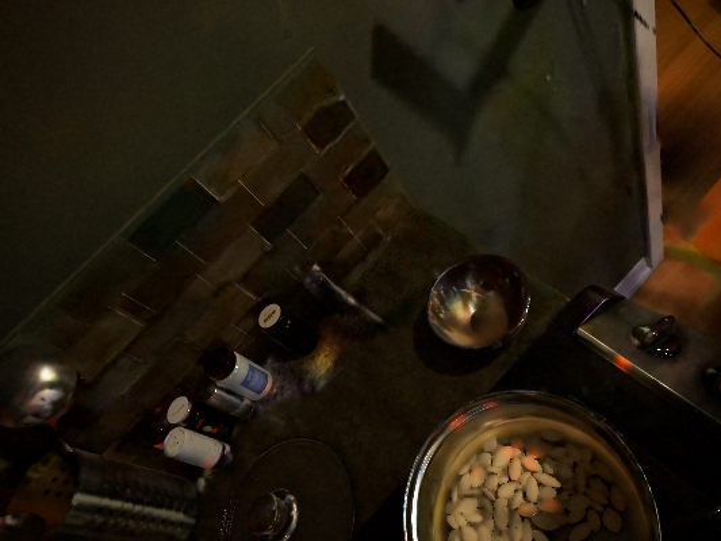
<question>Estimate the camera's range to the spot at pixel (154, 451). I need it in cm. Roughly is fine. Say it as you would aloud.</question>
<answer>seventy-two centimetres</answer>
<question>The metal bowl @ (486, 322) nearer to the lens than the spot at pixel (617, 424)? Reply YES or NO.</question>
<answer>NO</answer>
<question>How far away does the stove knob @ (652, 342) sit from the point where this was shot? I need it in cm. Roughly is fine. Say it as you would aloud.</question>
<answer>forty-nine centimetres</answer>
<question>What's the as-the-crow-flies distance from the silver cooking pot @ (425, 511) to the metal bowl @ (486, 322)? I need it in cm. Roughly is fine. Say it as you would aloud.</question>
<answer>twenty-six centimetres</answer>
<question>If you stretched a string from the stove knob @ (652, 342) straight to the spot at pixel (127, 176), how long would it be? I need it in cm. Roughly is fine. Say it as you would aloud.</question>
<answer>fifty-eight centimetres</answer>
